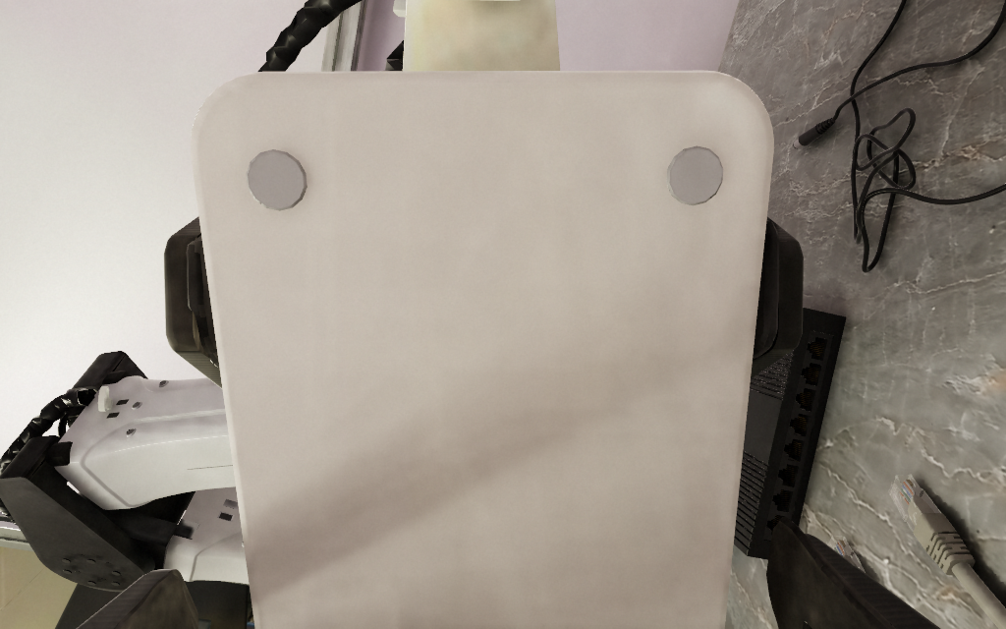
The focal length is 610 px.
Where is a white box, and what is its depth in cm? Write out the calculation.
Pixel: (400, 459)
Edge pixels: (217, 349), (753, 349)
Apparent size = 753 - 217 = 536 px
Actual size ~ 6.8 cm
Depth = focal length * actual size / apparent size = 610 * 6.8 / 536 = 7.7 cm
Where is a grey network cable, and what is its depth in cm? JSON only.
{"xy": [921, 514], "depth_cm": 24.5}
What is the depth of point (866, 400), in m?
0.30
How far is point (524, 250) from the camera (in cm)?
7.4
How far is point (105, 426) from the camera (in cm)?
32.1
